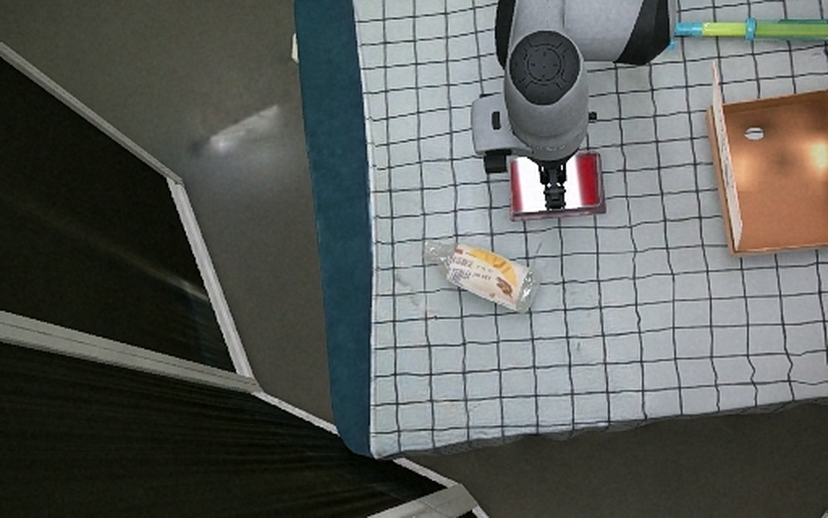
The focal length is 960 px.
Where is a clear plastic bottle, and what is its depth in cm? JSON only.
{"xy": [492, 272], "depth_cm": 126.4}
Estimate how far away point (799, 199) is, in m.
1.274
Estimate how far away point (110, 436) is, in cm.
85.3
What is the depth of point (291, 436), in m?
1.501
